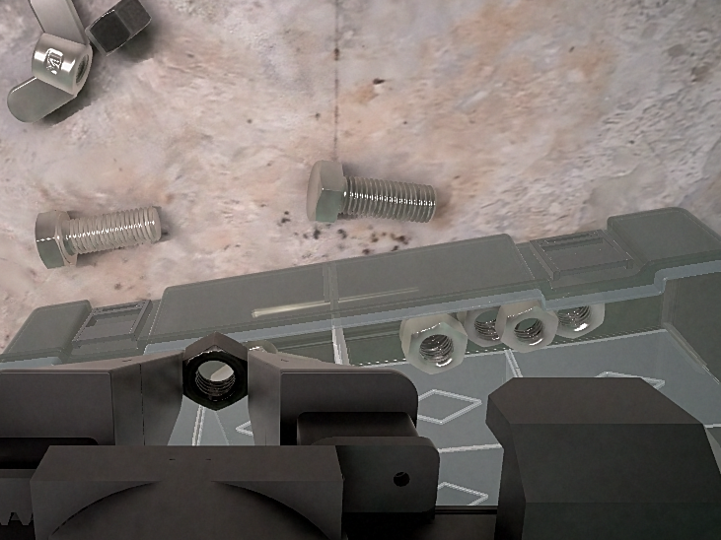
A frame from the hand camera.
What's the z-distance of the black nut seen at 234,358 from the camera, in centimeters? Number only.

19.2

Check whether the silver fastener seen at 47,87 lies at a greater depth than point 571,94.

No.

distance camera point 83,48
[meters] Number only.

0.214

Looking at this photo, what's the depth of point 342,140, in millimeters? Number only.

256

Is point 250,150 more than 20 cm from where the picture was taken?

Yes.

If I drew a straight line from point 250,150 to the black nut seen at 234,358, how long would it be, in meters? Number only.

0.098

